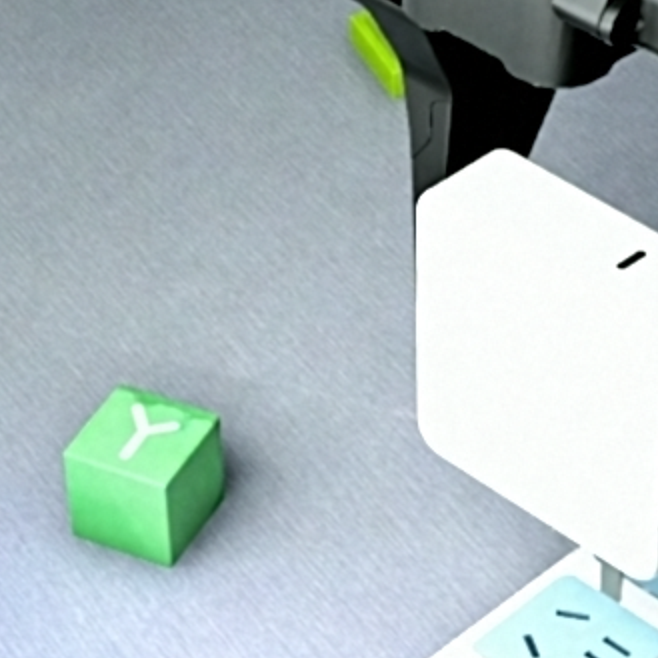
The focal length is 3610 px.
What's the depth of the spot at (547, 439) in this frame? Tell me briefly.
Roughly 0.796 meters from the viewpoint.
What's the depth of the green cube at pixel (145, 465) in this frame? Tell me briefly.
Roughly 0.887 meters from the viewpoint.
What's the depth of the white plug adapter at pixel (573, 363) in this frame? Tell me briefly.
Roughly 0.776 meters from the viewpoint.
What's the depth of the spot at (341, 173) in this frame? Tell me briefly.
Roughly 1.020 meters from the viewpoint.
